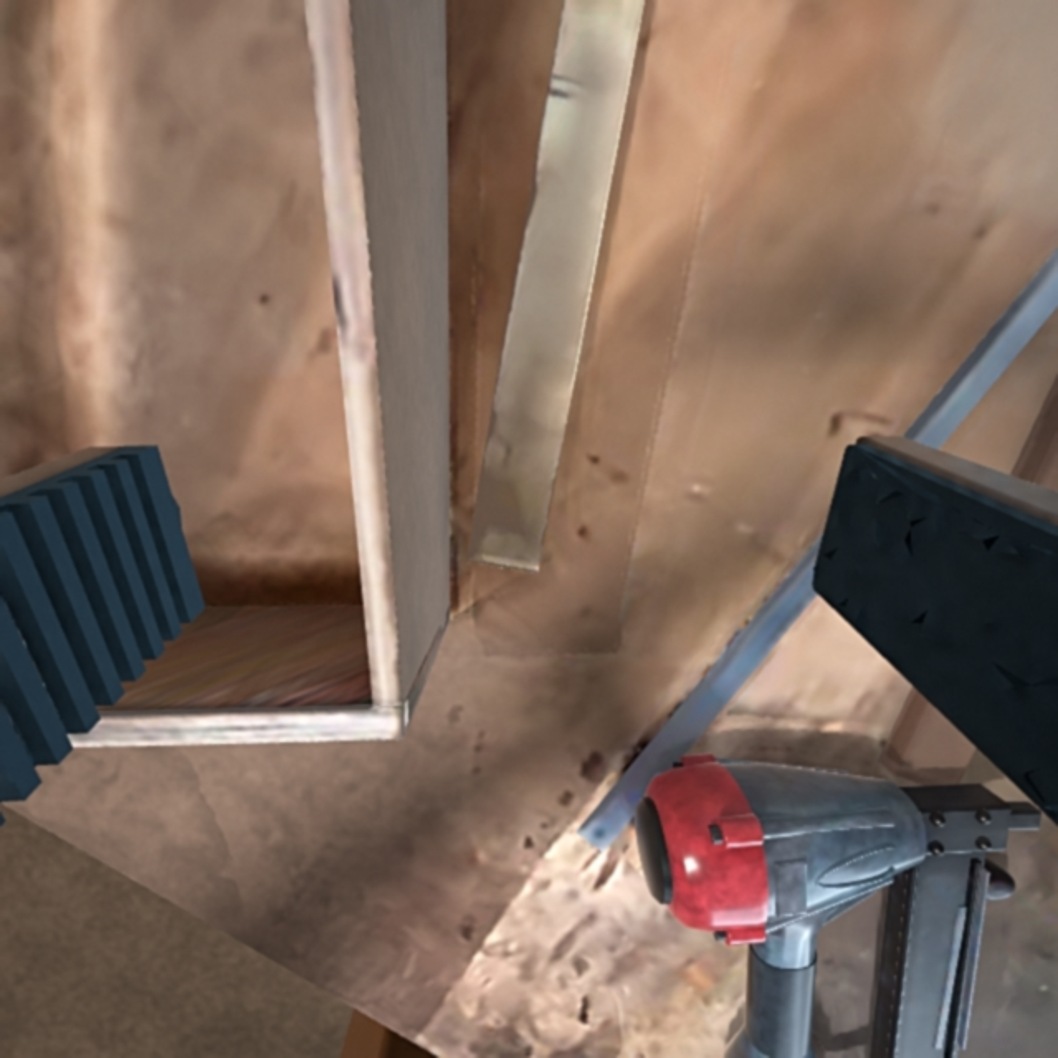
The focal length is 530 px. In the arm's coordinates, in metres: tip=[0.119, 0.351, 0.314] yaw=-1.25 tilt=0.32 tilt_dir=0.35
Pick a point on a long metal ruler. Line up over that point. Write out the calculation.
Long metal ruler: pixel (604, 825)
Spot straight below the gripper: (510, 484)
Gap right in the picture ≈ 0.066 m
Gap up in the picture ≈ -0.260 m
Picture right, in the arm's axes = (cos(yaw), sin(yaw)) = (cos(-1.25), sin(-1.25)) = (0.315, -0.949)
Picture up, in the arm's axes = (-sin(yaw), cos(yaw)) = (0.949, 0.315)
Move = gap right × picture right + gap up × picture up = 0.066 × (0.315, -0.949) + (-0.260) × (0.949, 0.315) = (-0.226, -0.145) m
Target = tip + move = (0.119, 0.351) + (-0.226, -0.145) = (-0.107, 0.206) m
Length of the move = √((-0.226)² + (-0.145)²) = 0.269 m
Already lined up (within 0.02 m)? 0.269 ≥ 0.02, so no
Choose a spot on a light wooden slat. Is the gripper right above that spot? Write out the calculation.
Light wooden slat: pixel (590, 73)
Spot straight below the gripper: (510, 484)
Gap right in the picture ≈ 0.055 m
Gap up in the picture ≈ 0.256 m
Picture right, in the arm's axes = (cos(yaw), sin(yaw)) = (cos(-1.25), sin(-1.25)) = (0.315, -0.949)
Picture up, in the arm's axes = (-sin(yaw), cos(yaw)) = (0.949, 0.315)
Move = gap right × picture right + gap up × picture up = 0.055 × (0.315, -0.949) + 0.256 × (0.949, 0.315) = (0.260, 0.028) m
Target = tip + move = (0.119, 0.351) + (0.260, 0.028) = (0.379, 0.379) m
Length of the move = √(0.260² + 0.028²) = 0.262 m
Lined up (within 0.02 m)? 0.262 ≥ 0.02, so no
